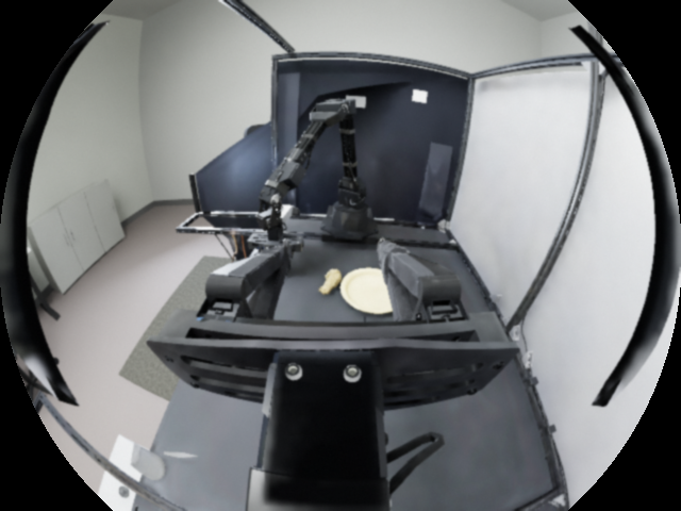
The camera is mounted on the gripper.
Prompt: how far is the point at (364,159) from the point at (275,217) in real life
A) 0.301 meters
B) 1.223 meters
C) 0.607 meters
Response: C

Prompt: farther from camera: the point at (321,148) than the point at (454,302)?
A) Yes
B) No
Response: A

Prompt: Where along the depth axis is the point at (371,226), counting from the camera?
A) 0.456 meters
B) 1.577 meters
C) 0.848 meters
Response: C

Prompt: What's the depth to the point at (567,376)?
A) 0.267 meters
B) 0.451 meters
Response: A

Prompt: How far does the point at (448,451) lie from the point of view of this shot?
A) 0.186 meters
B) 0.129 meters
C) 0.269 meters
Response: C

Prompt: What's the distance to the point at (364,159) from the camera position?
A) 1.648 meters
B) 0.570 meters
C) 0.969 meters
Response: C

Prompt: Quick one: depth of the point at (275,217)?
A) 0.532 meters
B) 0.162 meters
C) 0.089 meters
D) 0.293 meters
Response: A

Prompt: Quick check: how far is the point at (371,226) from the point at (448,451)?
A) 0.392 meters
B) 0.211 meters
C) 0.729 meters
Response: C

